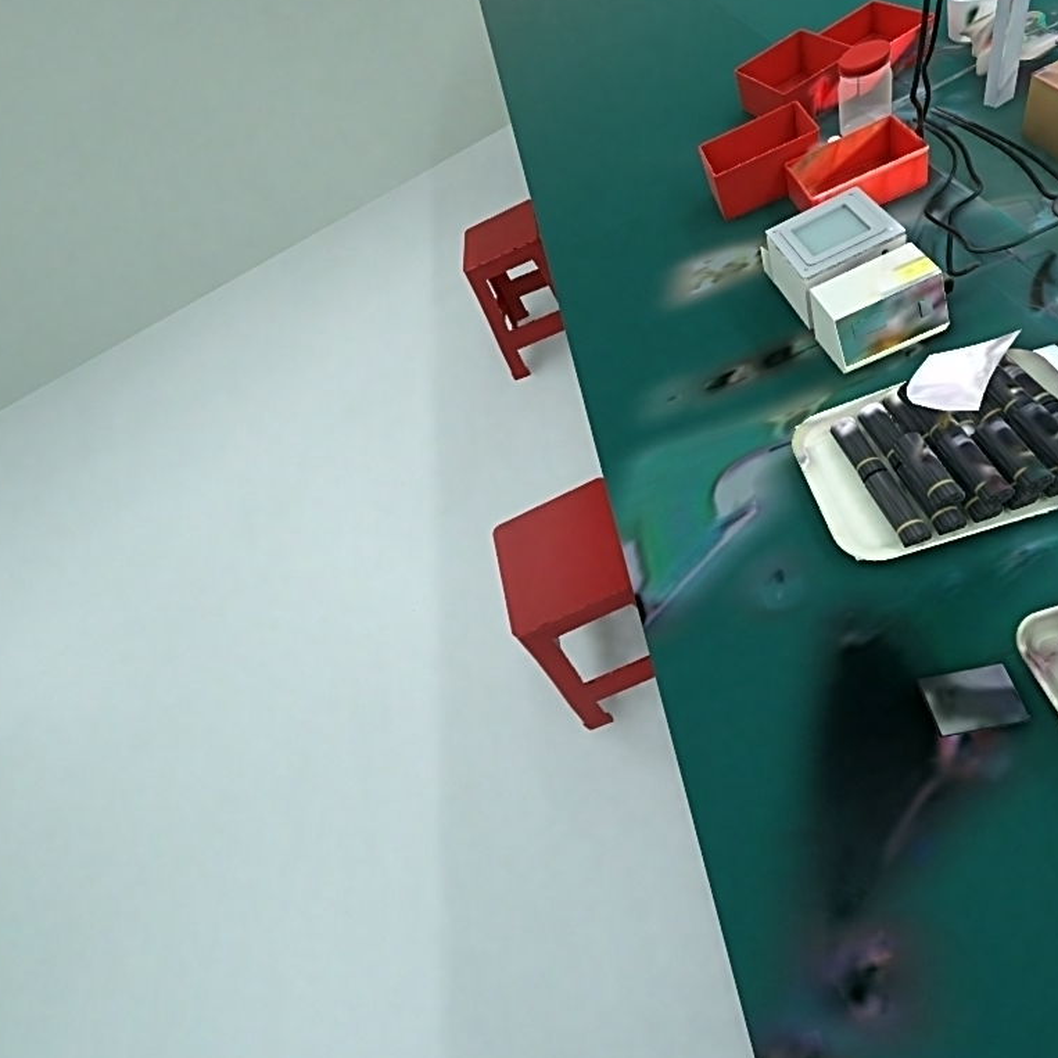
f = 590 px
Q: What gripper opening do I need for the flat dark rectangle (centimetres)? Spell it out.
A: five centimetres
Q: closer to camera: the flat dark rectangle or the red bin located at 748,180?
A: the flat dark rectangle
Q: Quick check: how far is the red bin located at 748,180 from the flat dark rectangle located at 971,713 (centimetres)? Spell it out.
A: ninety centimetres
